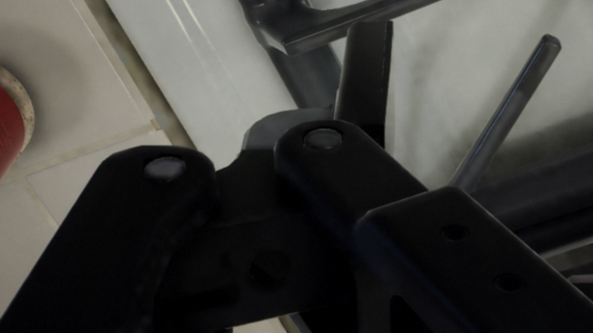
Lining the jaws up with the point at (289,68) requires a translation of 2.9 inches left and 3.1 inches down.
The lateral move that lines the hand up with the burner grate near (288,36) is 2.8 inches left.
Taken left-right from the claw, the point at (592,26) is located 1.5 inches right.
Counting only the direction the gripper points, the burner grate near (288,36) is ahead of the jaw tips by 5.3 inches.
In the gripper's forward direction, the gap from the tips to the point at (592,26) measures 7.6 inches.
